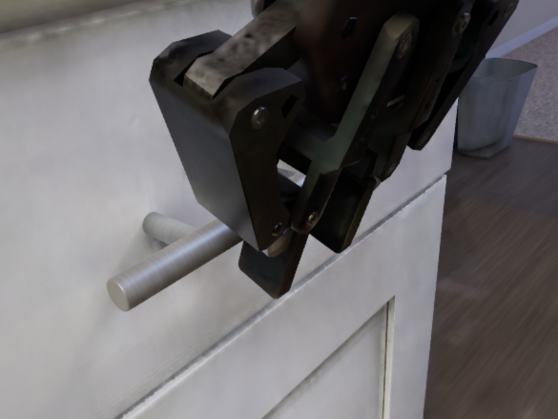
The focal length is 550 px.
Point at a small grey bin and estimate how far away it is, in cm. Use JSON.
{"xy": [500, 82], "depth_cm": 190.9}
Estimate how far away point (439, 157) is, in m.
0.384
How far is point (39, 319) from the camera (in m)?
0.193
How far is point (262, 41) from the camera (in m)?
0.120
